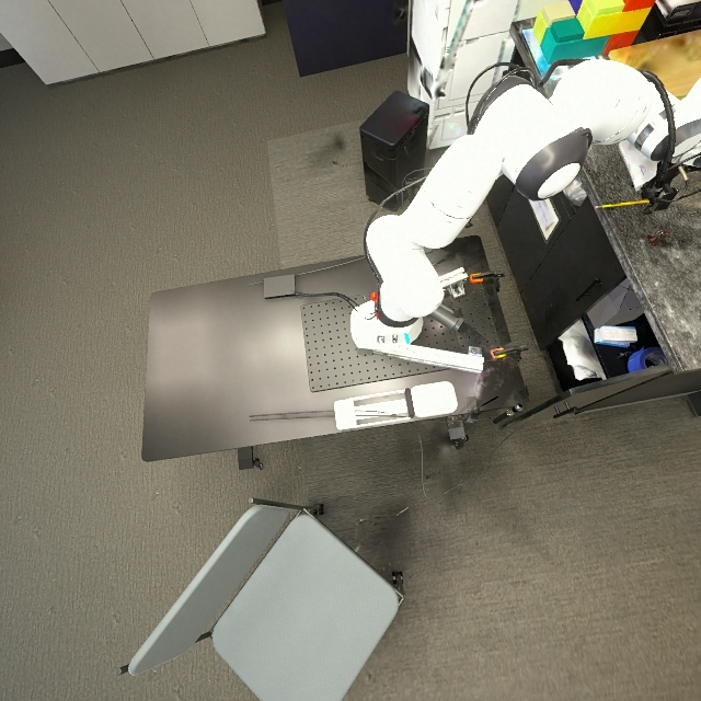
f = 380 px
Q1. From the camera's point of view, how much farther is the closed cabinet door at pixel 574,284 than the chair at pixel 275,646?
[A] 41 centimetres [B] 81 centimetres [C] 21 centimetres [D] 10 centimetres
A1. C

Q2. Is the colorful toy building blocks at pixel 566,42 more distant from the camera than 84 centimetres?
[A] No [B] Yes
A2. B

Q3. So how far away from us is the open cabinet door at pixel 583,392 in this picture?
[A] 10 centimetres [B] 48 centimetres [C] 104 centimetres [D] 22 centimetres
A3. C

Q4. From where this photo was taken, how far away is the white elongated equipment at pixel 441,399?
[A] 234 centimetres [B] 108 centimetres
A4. B

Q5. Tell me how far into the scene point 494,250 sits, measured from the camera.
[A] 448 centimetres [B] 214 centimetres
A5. B

